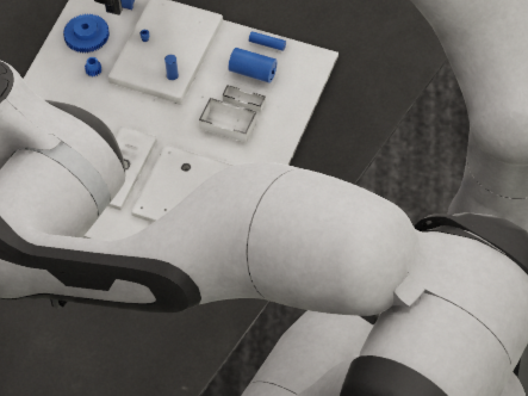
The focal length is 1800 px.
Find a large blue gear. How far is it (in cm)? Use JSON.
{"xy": [85, 30], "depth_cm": 245.1}
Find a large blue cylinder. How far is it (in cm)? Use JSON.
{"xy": [246, 61], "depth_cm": 238.3}
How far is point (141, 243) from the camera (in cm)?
147.3
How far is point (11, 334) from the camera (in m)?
2.194
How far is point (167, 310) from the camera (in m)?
1.485
